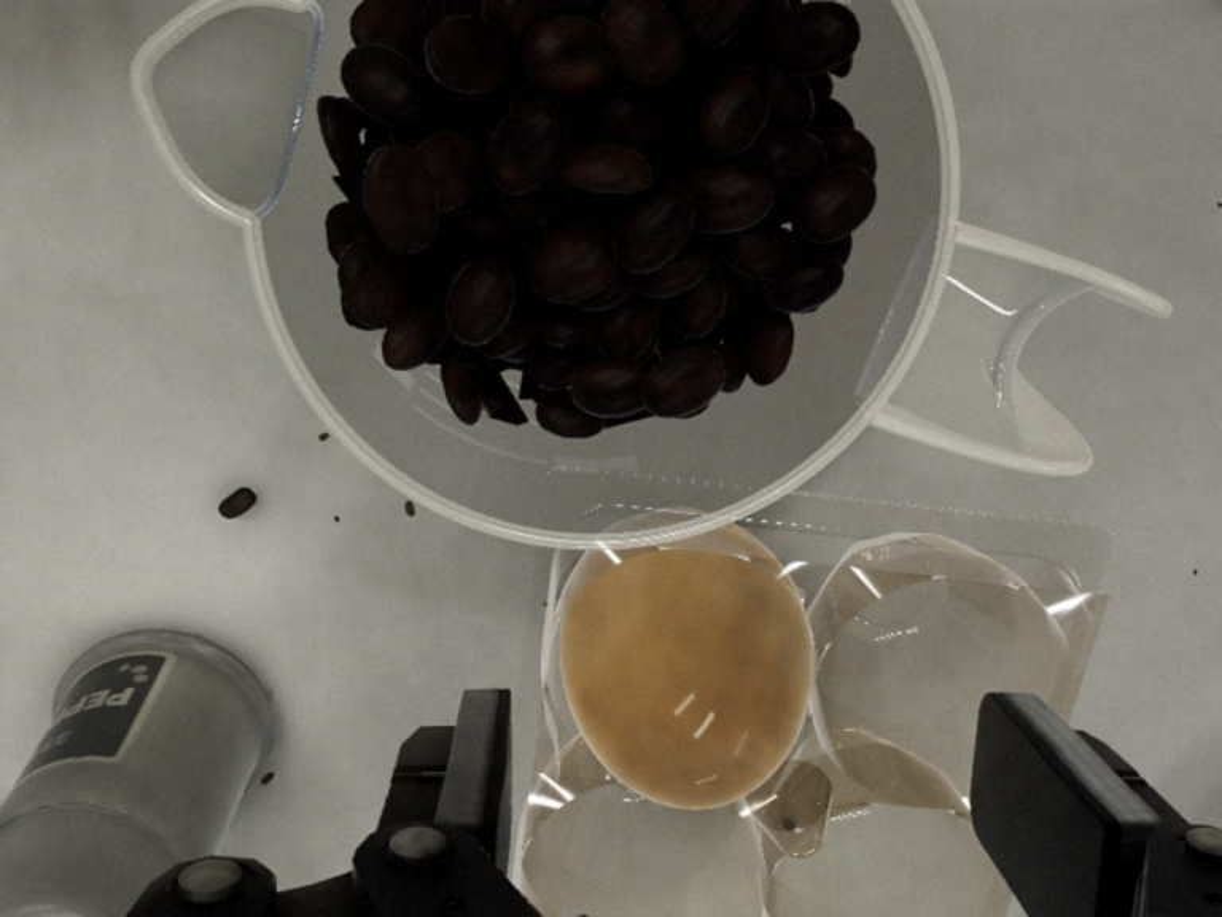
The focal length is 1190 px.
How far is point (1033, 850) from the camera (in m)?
0.146
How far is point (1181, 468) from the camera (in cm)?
24.8
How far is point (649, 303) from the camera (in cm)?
16.3
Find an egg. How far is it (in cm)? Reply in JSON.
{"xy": [692, 664], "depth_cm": 18.7}
